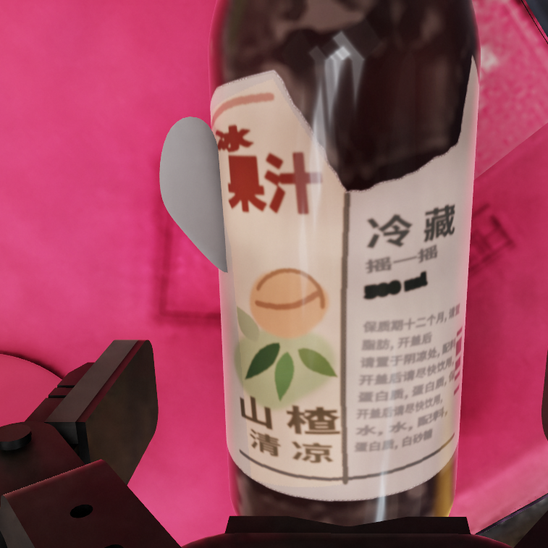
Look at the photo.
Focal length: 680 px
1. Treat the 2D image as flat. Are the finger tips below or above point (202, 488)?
above
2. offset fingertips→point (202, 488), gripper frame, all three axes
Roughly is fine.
0.05 metres left / 0.08 metres down / 0.07 metres forward
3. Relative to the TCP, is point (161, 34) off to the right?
no
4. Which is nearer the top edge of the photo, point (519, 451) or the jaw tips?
the jaw tips
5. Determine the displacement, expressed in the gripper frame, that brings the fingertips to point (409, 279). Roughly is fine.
0.01 metres right / 0.02 metres up / 0.01 metres forward
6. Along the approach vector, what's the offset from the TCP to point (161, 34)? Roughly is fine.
0.07 metres
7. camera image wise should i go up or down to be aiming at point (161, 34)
up
